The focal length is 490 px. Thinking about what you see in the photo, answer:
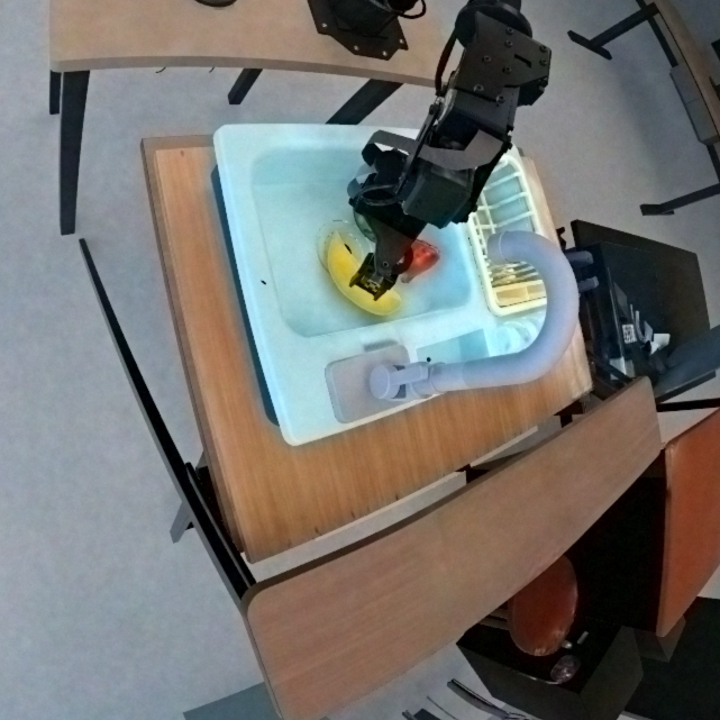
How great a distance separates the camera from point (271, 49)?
0.498m

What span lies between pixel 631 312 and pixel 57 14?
111.0 centimetres

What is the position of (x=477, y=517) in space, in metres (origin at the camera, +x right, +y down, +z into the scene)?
(0.111, 0.145, 0.431)

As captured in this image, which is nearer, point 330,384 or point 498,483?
point 330,384

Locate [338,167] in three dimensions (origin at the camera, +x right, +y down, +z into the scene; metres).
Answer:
(-0.018, -0.182, 0.440)

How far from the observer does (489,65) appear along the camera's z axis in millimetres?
225

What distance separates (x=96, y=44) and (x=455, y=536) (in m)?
0.604

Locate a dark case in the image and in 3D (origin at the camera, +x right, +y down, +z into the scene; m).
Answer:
(627, 297), at (0.577, -0.124, 0.942)

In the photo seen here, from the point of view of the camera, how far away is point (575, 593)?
1169 millimetres

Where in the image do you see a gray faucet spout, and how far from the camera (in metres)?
(565, 322), 0.253 metres

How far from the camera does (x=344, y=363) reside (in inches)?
14.69

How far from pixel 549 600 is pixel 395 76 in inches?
47.63

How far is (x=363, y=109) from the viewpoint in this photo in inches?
32.33

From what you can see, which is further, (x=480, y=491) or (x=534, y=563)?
(x=534, y=563)

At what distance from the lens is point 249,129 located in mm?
358

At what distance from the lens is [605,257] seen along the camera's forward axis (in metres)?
0.907

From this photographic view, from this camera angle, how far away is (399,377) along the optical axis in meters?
0.343

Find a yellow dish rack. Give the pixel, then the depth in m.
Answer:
[531, 290], 0.562 m

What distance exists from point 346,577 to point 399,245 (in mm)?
248

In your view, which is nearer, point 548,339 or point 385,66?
point 548,339
